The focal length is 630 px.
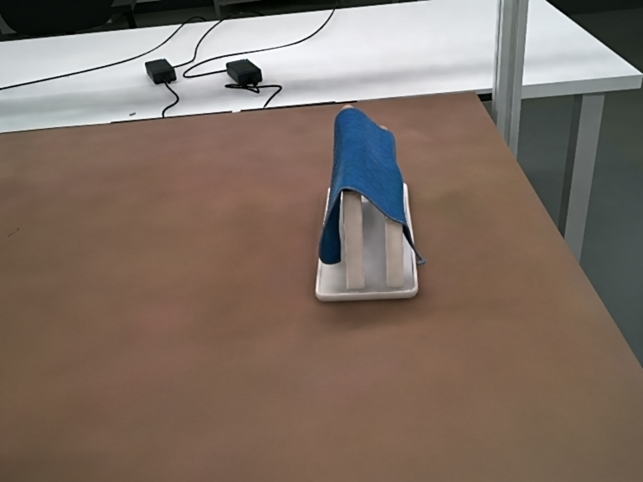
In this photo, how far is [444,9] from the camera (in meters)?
1.63

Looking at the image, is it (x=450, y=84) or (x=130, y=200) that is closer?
(x=130, y=200)

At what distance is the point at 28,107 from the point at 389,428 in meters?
1.10

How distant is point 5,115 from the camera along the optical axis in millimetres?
1249

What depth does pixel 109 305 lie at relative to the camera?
68.0 centimetres

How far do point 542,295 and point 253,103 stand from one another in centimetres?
72.1

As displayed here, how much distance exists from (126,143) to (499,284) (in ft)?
2.26

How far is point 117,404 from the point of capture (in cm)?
55.3

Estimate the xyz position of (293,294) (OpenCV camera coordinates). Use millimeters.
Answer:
(-29, 56, 663)

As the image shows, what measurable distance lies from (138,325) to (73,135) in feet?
1.97

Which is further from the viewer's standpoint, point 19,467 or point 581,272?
point 581,272

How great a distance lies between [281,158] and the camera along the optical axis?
0.95 m

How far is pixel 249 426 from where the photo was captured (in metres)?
0.52

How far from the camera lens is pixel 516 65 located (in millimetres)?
1036

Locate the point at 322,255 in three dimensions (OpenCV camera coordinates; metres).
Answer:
(0.001, 0.014, 0.611)

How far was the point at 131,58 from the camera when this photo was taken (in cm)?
152.5

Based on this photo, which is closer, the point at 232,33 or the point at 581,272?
the point at 581,272
